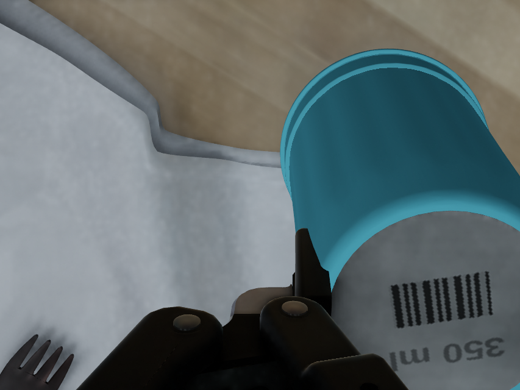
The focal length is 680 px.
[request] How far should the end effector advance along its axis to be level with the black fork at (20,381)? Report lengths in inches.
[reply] Looks like 4.3 in.
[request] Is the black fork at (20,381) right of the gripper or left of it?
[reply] The answer is left.
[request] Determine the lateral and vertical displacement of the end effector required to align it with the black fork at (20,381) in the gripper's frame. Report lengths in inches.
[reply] You'd move 6.1 in to the left and 4.5 in down.
